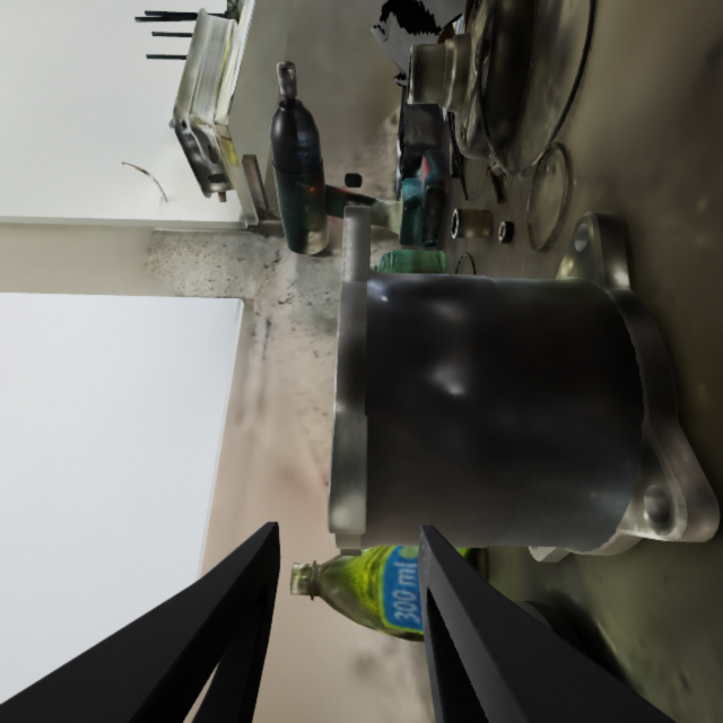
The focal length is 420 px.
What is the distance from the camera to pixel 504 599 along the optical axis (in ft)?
0.233

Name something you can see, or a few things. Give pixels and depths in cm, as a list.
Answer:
- brown metal socket (471,219): 33.3 cm
- cordless drill (307,194): 52.1 cm
- thin dark ring (562,211): 21.3 cm

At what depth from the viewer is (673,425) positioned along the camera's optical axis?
13.1cm

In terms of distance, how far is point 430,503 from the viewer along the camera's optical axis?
14.0 cm

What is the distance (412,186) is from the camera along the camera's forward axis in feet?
1.777

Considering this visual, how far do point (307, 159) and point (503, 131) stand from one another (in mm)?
263

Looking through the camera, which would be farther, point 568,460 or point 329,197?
point 329,197

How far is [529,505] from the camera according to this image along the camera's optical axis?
141mm

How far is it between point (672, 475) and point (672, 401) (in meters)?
0.024

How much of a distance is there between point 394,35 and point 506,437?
0.366 metres

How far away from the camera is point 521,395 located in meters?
0.135

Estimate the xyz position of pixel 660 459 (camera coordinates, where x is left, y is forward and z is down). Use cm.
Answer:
(-8.8, 12.5, 2.9)

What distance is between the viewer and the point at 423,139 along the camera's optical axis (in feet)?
1.844

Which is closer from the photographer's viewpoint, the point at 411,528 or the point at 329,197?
the point at 411,528

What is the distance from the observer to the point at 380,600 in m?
0.318

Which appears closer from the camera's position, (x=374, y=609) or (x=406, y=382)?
(x=406, y=382)

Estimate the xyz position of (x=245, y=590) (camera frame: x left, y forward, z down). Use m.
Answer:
(0.022, 0.081, 0.043)

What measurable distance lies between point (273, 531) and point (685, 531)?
11.1 centimetres
